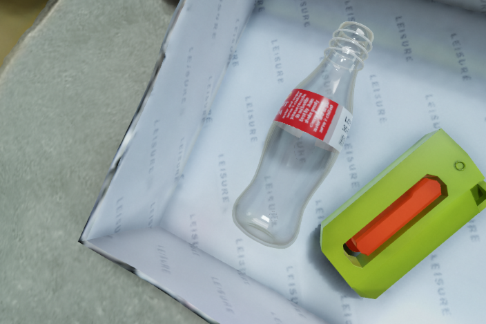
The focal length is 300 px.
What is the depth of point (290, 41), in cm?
15.8
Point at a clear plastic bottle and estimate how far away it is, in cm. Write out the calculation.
Location: (257, 211)
Edge pixels: (254, 240), (362, 24)
Size in the image = sqrt((362 - 254)^2 + (240 - 24)^2) = 241 px
Physical size: about 10.1 cm
Distance = focal length * physical size / size in the image = 300 * 10.1 / 241 = 12.6 cm
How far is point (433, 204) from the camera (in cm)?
12.1
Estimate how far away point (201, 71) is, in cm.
13.9
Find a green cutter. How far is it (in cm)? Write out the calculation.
Location: (404, 199)
Edge pixels: (336, 269), (470, 158)
Size in the image = sqrt((470 - 336)^2 + (269 - 158)^2) = 174 px
Physical size: about 7.0 cm
Distance = focal length * physical size / size in the image = 300 * 7.0 / 174 = 12.1 cm
